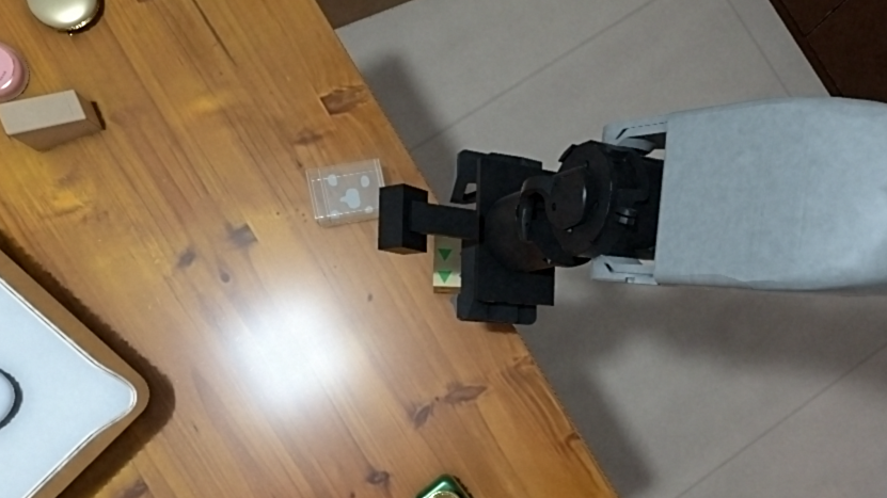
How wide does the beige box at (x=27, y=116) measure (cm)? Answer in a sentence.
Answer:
The beige box at (x=27, y=116) is approximately 4.6 cm in width.
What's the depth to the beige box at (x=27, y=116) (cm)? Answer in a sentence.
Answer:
The estimated depth of the beige box at (x=27, y=116) from the camera is 58.7 cm.
